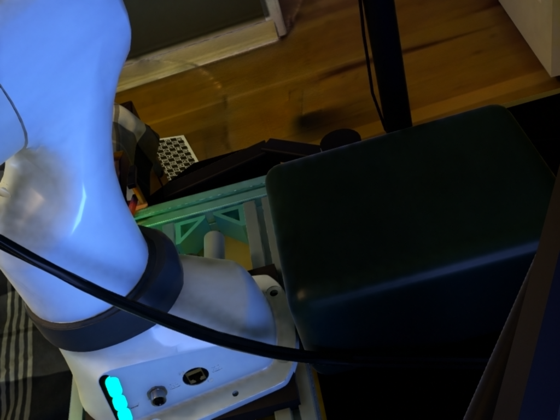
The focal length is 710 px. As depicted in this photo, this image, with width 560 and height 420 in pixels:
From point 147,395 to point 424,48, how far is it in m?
2.00

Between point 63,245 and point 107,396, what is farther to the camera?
point 107,396

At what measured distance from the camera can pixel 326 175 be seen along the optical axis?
717 mm

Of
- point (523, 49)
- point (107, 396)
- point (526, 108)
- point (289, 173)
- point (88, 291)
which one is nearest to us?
point (88, 291)

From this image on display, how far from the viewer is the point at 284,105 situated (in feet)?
7.72

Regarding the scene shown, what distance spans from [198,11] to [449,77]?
949mm

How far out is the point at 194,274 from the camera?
0.64m

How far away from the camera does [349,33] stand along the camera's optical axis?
2586 mm

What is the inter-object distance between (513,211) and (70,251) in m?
0.37

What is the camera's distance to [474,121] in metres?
0.72

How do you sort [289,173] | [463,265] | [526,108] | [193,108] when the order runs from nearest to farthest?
[463,265], [289,173], [526,108], [193,108]

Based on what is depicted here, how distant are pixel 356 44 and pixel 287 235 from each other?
196.7 cm

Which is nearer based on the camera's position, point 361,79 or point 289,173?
point 289,173

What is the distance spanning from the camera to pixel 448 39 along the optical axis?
240.1cm

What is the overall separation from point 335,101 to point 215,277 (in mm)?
1719

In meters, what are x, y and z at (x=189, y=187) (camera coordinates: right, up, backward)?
(-0.119, 0.030, -0.933)

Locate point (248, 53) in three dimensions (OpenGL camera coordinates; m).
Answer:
(-0.118, 0.587, -2.658)

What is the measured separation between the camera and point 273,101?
2382mm

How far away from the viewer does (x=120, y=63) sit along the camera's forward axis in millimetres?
521

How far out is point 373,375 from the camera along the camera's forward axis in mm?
679

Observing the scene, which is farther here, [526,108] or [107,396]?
[526,108]

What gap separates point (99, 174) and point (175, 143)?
1811 mm

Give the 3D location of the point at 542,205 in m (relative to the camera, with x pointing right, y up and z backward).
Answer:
(0.229, 0.004, -0.617)
